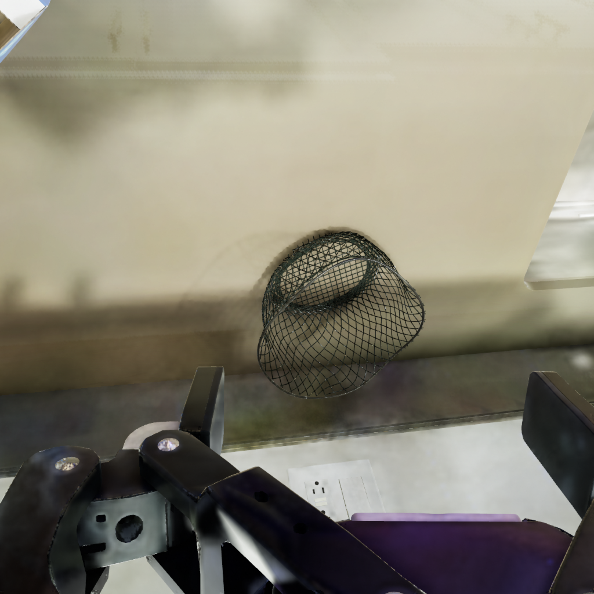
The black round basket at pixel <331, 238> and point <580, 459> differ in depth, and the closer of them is point <580, 459>.
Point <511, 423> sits 79.4 centimetres from the camera.
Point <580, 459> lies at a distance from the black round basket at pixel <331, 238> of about 52.4 centimetres.
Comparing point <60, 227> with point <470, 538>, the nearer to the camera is point <470, 538>.
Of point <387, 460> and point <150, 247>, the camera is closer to point <150, 247>.
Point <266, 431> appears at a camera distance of 74.1 centimetres.
